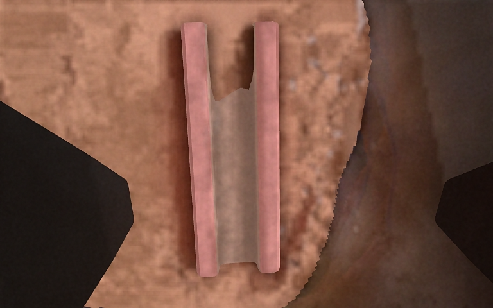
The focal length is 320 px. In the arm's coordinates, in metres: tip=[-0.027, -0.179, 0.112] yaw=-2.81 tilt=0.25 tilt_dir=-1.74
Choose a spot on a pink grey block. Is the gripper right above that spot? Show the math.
Pink grey block: pixel (247, 129)
Going straight down, the gripper lands at: (241, 140)
Offset right in the picture ~ 0.003 m
Offset up in the picture ~ 0.006 m
Picture right, in the arm's axes = (cos(yaw), sin(yaw)) = (cos(-2.81), sin(-2.81)) = (-0.946, -0.326)
Picture up, in the arm's axes = (-sin(yaw), cos(yaw)) = (0.326, -0.946)
Move = offset right * picture right + offset up * picture up = 0.003 * (-0.946, -0.326) + 0.006 * (0.326, -0.946) = (-0.001, -0.007) m
New position = tip + move = (-0.027, -0.179) + (-0.001, -0.007) = (-0.028, -0.186) m
Distance to move = sqrt((-0.001)**2 + (-0.007)**2) = 0.007 m
Lined up (within 0.02 m)? 0.007 < 0.02, so yes
